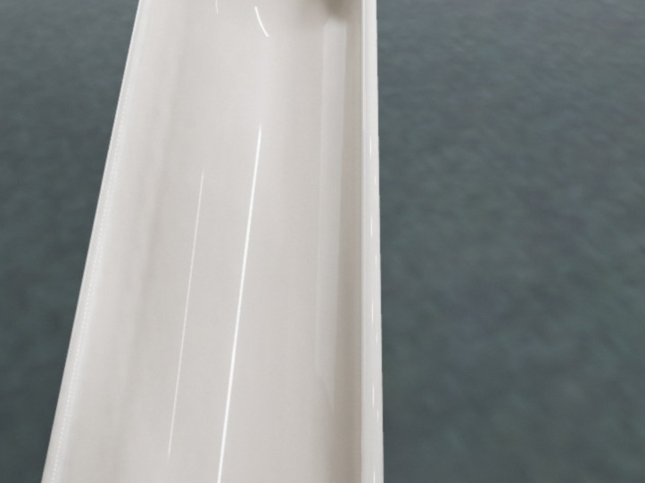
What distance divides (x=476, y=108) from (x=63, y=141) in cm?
11.9

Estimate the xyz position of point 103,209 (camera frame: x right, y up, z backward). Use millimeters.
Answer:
(-21, 3, -82)

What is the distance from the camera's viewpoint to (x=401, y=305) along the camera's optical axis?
183 mm

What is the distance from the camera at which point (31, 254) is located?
201 mm

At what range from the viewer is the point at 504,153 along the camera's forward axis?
0.740ft

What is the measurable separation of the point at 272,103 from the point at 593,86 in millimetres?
162

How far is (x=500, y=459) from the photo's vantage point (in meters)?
0.152

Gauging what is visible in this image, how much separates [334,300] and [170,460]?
2.4 cm

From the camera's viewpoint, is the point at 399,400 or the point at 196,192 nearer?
the point at 196,192

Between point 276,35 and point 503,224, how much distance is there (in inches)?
3.78

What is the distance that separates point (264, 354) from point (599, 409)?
9.1 centimetres

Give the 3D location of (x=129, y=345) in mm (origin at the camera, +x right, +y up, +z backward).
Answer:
(-20, -11, -86)

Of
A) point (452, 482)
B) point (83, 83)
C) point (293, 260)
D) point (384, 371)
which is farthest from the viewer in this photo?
point (83, 83)

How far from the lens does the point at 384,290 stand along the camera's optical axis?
0.613ft

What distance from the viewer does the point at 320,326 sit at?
0.308ft

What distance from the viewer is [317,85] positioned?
11.8cm

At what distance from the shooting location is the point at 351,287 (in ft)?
0.301

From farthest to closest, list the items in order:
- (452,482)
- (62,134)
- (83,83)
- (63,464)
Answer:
(83,83)
(62,134)
(452,482)
(63,464)

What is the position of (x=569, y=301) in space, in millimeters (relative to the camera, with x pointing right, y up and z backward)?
(54, -13, -182)

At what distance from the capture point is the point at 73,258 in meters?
0.199

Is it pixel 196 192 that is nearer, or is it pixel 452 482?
pixel 196 192

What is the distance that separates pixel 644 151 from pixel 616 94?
0.030 m

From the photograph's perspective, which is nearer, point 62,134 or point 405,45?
point 62,134
